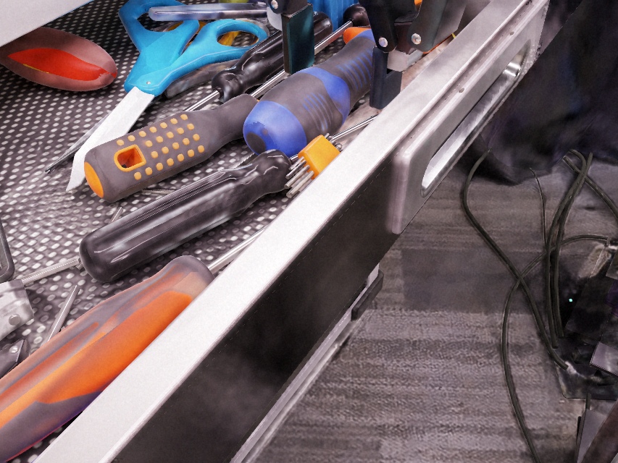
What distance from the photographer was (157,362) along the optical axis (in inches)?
8.00

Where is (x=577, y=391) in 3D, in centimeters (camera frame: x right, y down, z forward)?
(45.8, 27.3, 113.7)

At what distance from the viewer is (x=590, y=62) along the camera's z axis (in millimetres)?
1426

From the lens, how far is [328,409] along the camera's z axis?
3.643 ft

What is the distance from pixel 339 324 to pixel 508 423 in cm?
34.4

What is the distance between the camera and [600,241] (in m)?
1.404

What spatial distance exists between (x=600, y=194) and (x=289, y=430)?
35.76 inches

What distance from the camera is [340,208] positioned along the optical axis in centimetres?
25.6

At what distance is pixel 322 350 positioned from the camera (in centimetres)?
98.0

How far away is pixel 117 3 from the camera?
0.507 metres

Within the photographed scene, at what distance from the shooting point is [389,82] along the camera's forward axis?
0.352 m

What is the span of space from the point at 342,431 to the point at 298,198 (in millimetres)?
892

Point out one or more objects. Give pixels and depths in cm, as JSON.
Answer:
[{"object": "black handled screwdriver", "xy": [134, 228], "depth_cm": 29.2}, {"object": "drawer", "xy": [232, 346], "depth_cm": 22.1}, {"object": "grey metal clamp", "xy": [15, 309], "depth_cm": 27.3}]

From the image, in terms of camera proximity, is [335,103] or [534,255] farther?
[534,255]

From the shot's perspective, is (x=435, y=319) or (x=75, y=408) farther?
(x=435, y=319)

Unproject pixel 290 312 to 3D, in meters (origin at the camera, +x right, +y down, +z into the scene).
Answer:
(-0.007, 0.031, 0.254)

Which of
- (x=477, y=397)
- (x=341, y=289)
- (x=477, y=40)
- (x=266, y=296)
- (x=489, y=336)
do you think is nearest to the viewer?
(x=266, y=296)

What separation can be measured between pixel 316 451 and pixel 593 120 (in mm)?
1023
